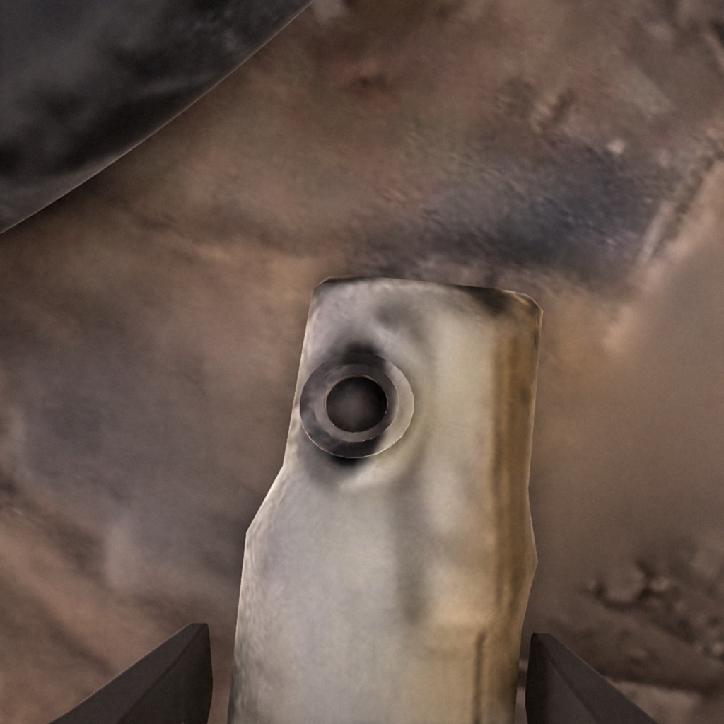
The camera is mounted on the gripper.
real distance the spot at (x=138, y=196) to the spot at (x=392, y=240) ... 5.1 cm
further back: the spot at (x=411, y=317) or the spot at (x=577, y=192) ... the spot at (x=577, y=192)
d(the spot at (x=182, y=203), the spot at (x=244, y=249)) ... 1.5 cm
the spot at (x=244, y=249) observed depth ... 13.8 cm
estimated 3D distance, the spot at (x=310, y=208) to the spot at (x=577, y=192) ... 5.3 cm
viewer distance to the spot at (x=182, y=203) ... 13.7 cm
